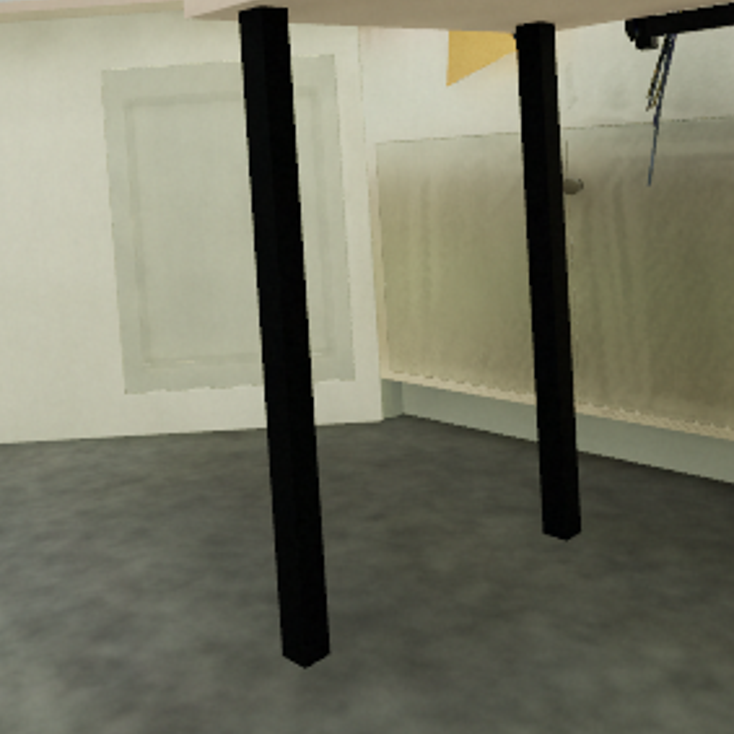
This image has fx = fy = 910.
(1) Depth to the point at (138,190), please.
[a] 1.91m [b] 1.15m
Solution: [a]
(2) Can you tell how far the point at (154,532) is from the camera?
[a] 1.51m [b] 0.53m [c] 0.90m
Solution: [a]
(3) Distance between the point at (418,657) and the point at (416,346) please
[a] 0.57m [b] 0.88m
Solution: [b]
